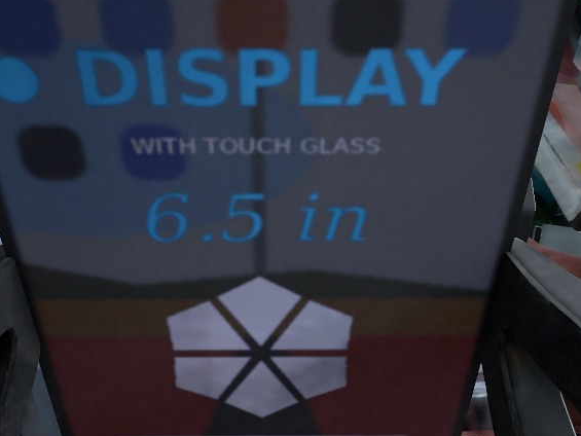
Input: Which is the far one, the spot at (x=39, y=338) or the spot at (x=281, y=1)?
Options: the spot at (x=39, y=338) | the spot at (x=281, y=1)
Output: the spot at (x=39, y=338)
Input: What distance is the spot at (x=450, y=213) from the camera at?
Options: 100 millimetres | 195 millimetres | 51 millimetres
Output: 100 millimetres
Input: Determine whether the spot at (x=223, y=193) is positioned at a distance of less than 160 millimetres from the camera.
Options: No | Yes
Output: Yes
